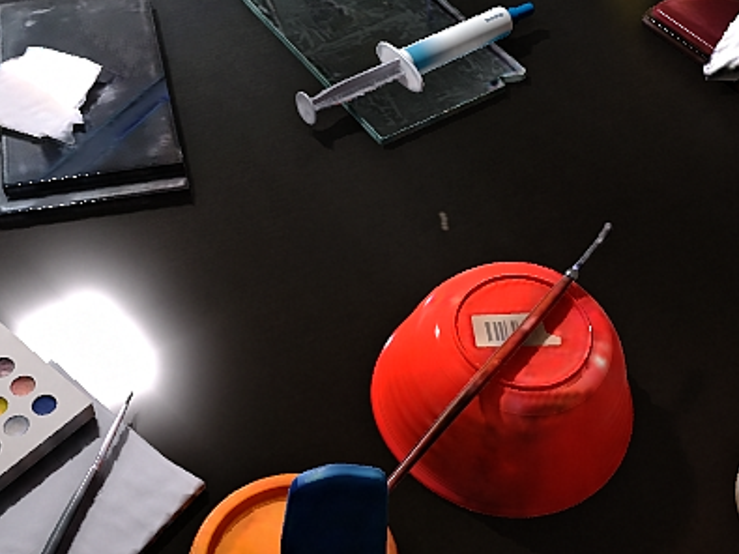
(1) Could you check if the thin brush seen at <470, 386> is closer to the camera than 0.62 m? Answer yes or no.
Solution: Yes.
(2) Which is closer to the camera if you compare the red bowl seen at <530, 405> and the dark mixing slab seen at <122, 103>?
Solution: The red bowl.
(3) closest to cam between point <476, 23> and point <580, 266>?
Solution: Point <580, 266>.
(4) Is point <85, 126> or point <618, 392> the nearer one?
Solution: Point <618, 392>.
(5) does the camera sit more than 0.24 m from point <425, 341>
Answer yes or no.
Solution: Yes.
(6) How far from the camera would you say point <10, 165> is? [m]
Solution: 0.486 m.
